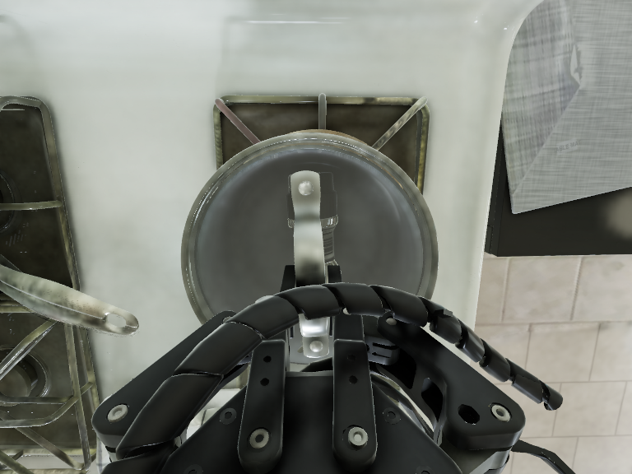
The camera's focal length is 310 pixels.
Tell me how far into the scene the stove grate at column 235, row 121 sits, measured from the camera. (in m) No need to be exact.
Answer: ~0.29 meters.
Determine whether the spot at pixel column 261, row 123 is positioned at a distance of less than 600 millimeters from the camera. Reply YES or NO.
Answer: YES.
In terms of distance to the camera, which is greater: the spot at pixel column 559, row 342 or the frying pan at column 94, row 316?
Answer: The spot at pixel column 559, row 342.
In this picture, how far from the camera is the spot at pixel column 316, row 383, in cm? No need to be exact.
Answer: ~10 centimeters.
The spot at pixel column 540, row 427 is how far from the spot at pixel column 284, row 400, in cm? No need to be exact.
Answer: ~197 centimeters.
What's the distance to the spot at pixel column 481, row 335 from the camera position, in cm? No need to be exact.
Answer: ~138 centimeters.
